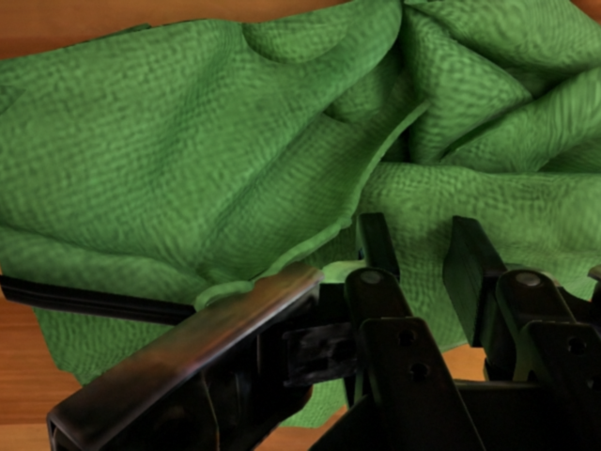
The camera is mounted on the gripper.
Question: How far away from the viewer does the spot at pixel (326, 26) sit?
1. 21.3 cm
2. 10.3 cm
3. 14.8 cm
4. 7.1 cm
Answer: 3

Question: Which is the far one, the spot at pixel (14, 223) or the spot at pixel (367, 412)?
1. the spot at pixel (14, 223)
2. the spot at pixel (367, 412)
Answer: 1

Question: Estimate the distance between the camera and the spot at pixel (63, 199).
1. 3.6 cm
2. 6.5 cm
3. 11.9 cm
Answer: 3

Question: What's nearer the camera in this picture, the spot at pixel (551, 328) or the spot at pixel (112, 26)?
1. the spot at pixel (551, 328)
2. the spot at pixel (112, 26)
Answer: 1

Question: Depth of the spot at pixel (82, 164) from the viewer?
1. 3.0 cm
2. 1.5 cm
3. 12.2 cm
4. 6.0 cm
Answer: 3

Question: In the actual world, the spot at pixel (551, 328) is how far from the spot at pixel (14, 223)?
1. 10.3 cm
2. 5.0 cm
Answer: 1

